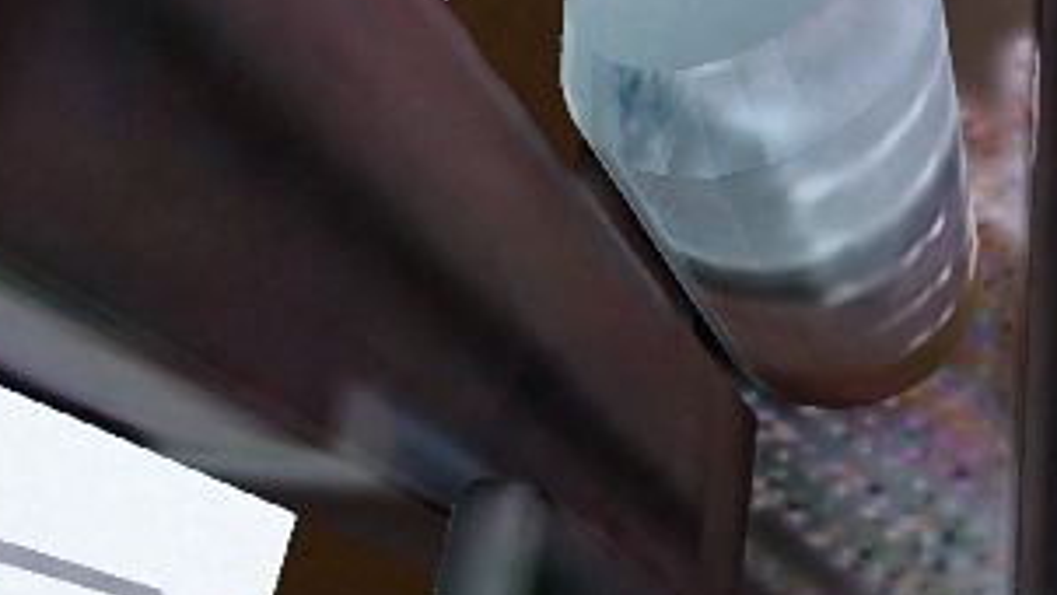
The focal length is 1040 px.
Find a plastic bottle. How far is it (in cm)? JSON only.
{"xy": [796, 176], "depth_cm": 20.3}
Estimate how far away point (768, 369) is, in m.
0.291
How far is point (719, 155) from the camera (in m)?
0.199
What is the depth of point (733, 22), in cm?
18.8
